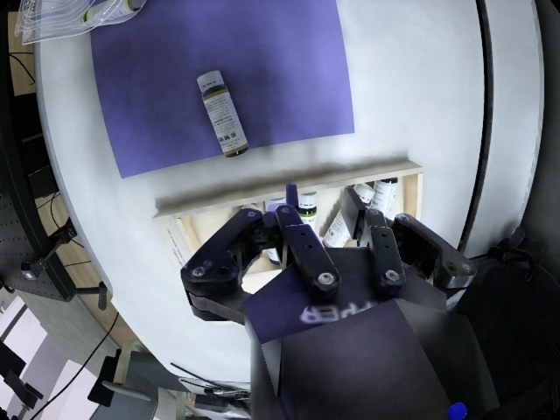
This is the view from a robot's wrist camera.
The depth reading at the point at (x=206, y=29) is 16.5 centimetres.
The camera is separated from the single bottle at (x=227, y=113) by 18.4 centimetres.
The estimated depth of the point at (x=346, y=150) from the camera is 22.3 centimetres.
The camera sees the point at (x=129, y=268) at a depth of 29.5 centimetres.
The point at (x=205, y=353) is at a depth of 39.9 centimetres.
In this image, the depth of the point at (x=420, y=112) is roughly 20.1 centimetres.
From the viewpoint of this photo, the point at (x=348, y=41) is 17.3 centimetres away.
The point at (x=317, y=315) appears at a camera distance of 7.2 centimetres.
